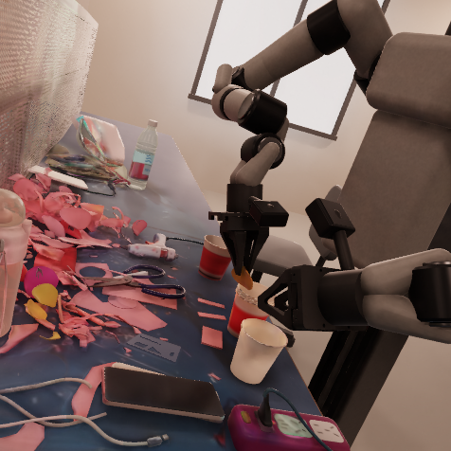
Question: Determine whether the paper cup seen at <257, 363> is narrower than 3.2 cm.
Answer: no

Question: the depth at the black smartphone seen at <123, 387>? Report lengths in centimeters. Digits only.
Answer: 57.8

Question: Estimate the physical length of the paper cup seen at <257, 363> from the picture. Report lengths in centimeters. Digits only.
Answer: 9.8

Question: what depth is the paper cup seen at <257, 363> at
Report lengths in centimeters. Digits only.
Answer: 68.4

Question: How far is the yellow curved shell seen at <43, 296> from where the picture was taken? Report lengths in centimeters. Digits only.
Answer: 69.3

